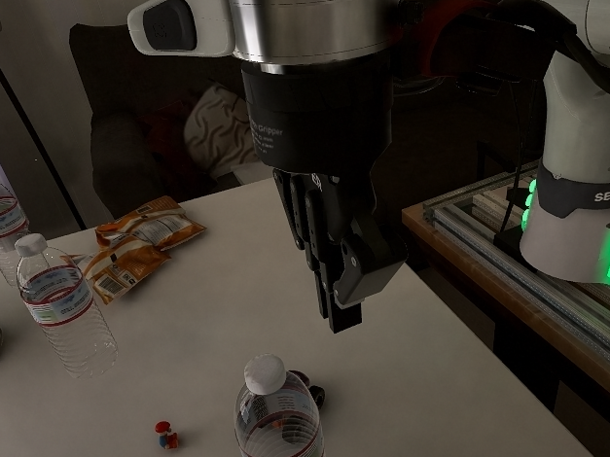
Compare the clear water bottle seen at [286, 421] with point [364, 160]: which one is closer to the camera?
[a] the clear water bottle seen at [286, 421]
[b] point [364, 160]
[b] point [364, 160]
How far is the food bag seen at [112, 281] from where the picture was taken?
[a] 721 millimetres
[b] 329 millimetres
[a] 721 millimetres
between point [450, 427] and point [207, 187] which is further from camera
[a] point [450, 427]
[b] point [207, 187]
[b] point [207, 187]
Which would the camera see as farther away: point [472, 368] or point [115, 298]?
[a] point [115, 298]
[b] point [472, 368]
[a] point [115, 298]
